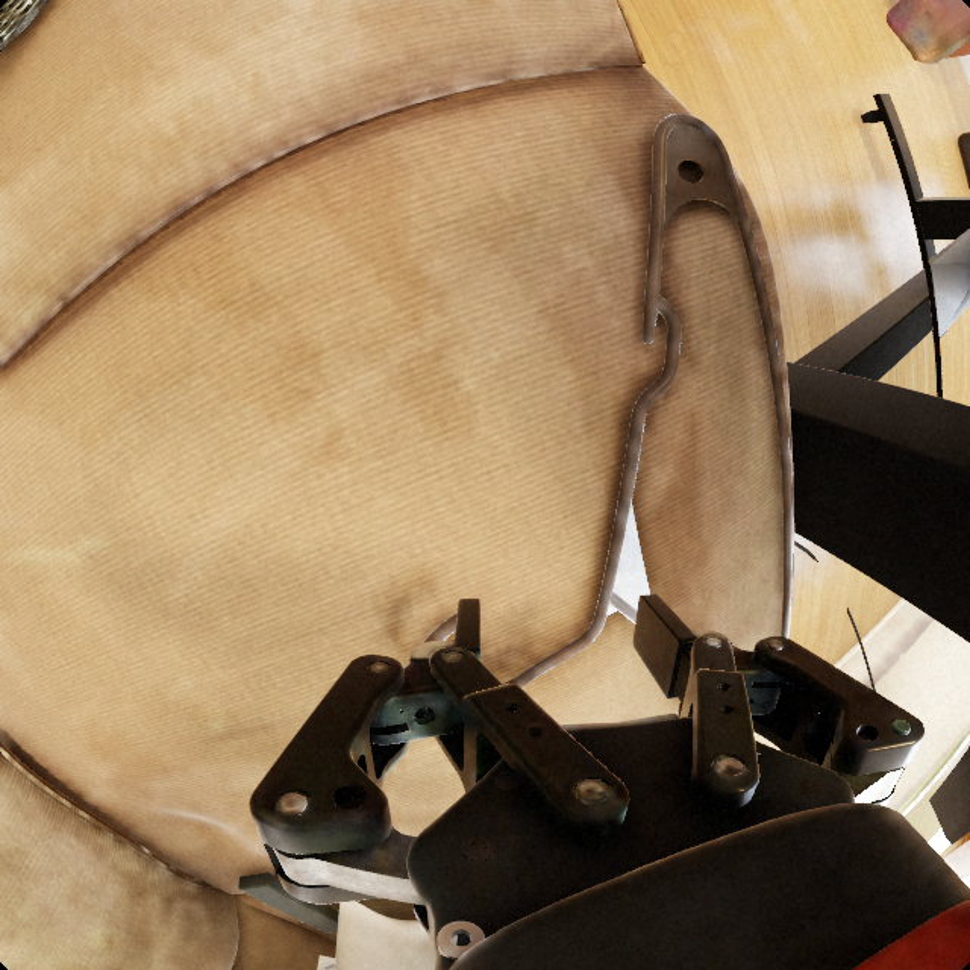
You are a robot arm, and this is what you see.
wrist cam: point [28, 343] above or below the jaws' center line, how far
Go 120 mm up.

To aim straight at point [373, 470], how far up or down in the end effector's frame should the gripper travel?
Roughly 49 mm up.

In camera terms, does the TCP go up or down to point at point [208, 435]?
It's up.

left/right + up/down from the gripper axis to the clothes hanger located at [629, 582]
Move the gripper 49 mm right and 12 mm down.

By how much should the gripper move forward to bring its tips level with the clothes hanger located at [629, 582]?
Roughly 59 mm.

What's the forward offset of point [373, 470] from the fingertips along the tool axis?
Point [373, 470]: 37 mm.

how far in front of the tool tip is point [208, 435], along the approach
Approx. 25 mm.

